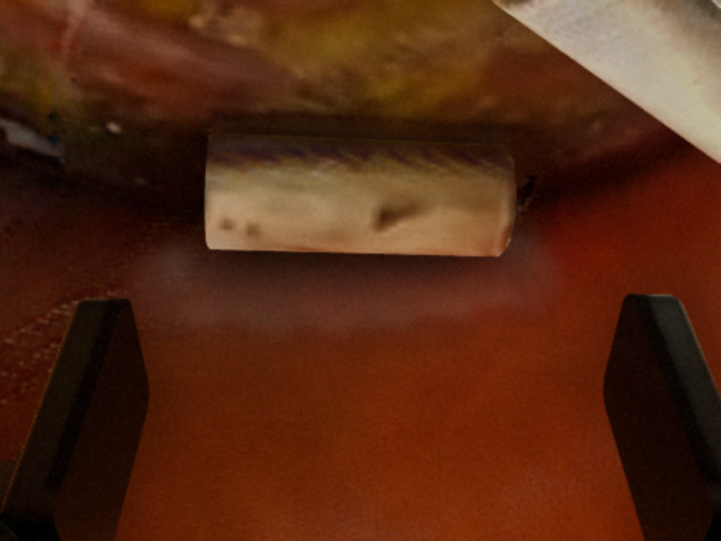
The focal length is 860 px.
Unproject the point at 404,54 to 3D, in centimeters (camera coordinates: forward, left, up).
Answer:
(15.0, -0.8, 3.8)

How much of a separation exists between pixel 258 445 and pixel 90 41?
0.08 m

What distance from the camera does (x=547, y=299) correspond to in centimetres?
17.7

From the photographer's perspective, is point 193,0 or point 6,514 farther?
point 193,0

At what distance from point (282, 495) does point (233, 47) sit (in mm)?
84

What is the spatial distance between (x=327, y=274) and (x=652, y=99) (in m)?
0.08

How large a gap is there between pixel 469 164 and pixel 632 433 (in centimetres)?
6.3

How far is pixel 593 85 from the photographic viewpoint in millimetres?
158

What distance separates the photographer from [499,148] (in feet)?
0.54

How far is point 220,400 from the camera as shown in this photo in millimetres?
171

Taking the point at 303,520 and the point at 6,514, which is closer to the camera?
the point at 6,514

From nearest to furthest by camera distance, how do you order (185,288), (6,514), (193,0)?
(6,514), (193,0), (185,288)

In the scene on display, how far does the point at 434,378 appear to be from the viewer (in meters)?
0.17

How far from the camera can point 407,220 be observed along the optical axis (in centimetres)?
15.9

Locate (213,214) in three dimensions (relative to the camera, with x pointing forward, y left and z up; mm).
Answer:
(155, 27, 10)

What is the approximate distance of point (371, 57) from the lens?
0.15 metres

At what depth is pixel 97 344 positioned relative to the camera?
0.11 meters
